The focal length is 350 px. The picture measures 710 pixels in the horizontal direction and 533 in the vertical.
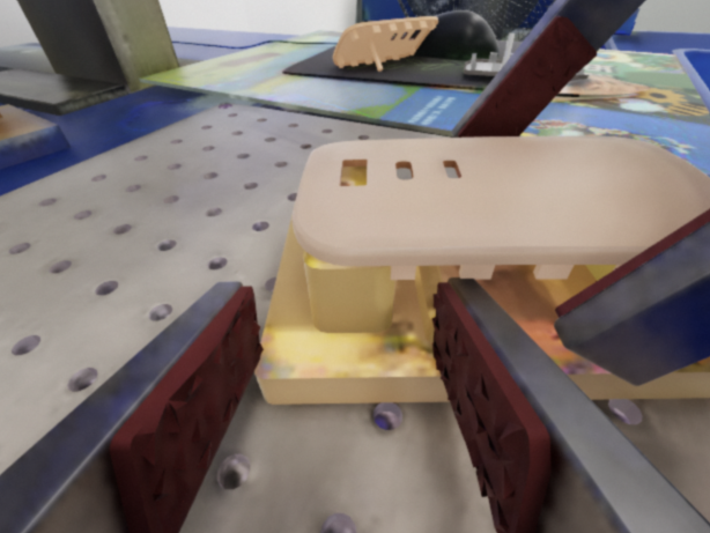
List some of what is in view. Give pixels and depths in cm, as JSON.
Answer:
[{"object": "peach cover", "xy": [479, 226], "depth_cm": 6.6}, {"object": "colourful printed board", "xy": [222, 79], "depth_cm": 29.6}]

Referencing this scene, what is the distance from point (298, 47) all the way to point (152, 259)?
1.201 ft

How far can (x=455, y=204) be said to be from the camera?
70 millimetres

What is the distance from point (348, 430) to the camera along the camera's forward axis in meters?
0.076

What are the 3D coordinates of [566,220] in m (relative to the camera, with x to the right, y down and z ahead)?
(0.040, -0.009, 0.066)

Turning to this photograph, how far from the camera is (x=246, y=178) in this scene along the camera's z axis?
0.164 metres

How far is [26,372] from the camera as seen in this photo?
89 mm

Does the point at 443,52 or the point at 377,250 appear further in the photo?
the point at 443,52

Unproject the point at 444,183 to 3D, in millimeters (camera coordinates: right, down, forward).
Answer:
(20, -18, 75)

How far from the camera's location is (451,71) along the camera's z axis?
0.964ft

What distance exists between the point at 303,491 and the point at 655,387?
0.255 ft

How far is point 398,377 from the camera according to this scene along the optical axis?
72 mm

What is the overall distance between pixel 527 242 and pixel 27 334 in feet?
0.427

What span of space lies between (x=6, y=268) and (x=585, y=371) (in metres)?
0.174

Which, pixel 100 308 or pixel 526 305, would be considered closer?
pixel 526 305

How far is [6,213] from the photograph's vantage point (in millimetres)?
146

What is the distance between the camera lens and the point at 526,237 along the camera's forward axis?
6.4cm

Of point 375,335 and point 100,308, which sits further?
point 100,308
